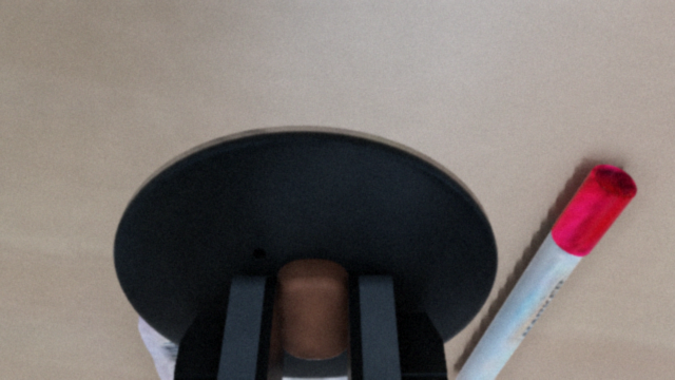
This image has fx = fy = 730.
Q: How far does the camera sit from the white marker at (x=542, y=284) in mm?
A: approx. 282 mm
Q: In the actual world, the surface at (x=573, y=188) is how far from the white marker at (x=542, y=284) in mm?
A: approx. 41 mm
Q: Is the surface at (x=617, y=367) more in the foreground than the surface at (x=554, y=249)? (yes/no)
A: no
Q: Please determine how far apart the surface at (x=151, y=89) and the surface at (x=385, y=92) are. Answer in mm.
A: approx. 77 mm
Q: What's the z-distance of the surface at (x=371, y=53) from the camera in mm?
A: approx. 227 mm
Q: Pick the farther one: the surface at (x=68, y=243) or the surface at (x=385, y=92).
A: the surface at (x=68, y=243)
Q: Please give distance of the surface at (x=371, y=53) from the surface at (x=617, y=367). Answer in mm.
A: approx. 216 mm
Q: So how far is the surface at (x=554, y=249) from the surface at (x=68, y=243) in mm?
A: approx. 190 mm
